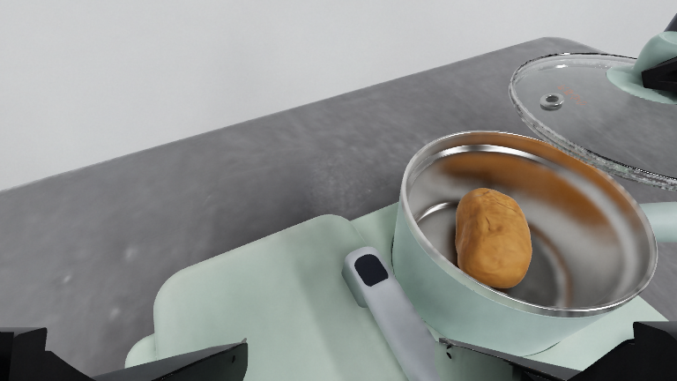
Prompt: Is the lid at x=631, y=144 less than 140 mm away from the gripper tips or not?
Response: no

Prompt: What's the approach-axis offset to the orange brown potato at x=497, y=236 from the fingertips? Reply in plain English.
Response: Looking down the gripper's axis, the fingertips are behind the orange brown potato at x=497, y=236 by 122 mm.

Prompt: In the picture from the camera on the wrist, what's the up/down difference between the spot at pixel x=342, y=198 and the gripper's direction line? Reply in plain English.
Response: In the tool frame, the spot at pixel x=342, y=198's up/down displacement from the approach line is 80 mm up.

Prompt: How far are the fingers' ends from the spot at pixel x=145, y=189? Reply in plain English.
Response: Right now, the spot at pixel x=145, y=189 is 415 mm from the gripper tips.

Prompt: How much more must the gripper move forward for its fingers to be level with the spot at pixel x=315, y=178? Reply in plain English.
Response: To be level with the spot at pixel x=315, y=178, the gripper must still advance 316 mm.

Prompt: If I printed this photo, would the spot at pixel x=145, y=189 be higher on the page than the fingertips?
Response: Yes.

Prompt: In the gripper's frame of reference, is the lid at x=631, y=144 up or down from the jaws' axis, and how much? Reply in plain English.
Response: For the arm to point straight at the lid at x=631, y=144, its up/down shift in gripper coordinates is 89 mm up.

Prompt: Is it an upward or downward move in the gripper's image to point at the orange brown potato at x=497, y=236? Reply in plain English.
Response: Judging by the wrist camera, the tool tip reaches alignment with the orange brown potato at x=497, y=236 by moving up.

